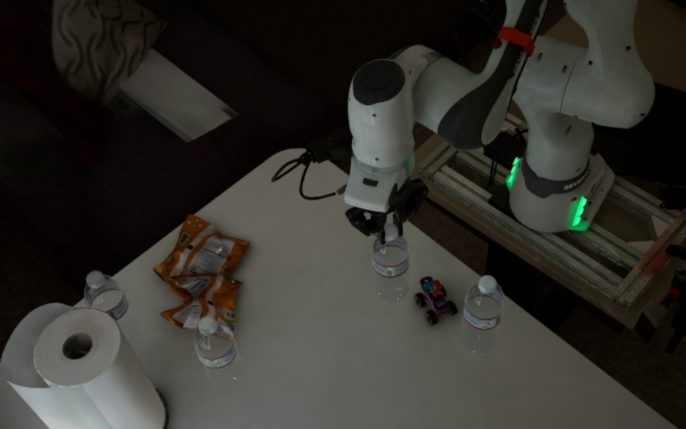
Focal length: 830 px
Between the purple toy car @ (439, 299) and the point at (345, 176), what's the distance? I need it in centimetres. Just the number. 37
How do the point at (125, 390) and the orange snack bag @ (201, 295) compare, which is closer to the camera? point at (125, 390)
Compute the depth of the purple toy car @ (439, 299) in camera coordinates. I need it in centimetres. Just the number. 146
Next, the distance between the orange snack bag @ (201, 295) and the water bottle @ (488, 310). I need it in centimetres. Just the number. 52
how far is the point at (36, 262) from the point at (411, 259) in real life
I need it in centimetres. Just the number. 142
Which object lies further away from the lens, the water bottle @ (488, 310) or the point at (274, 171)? point at (274, 171)
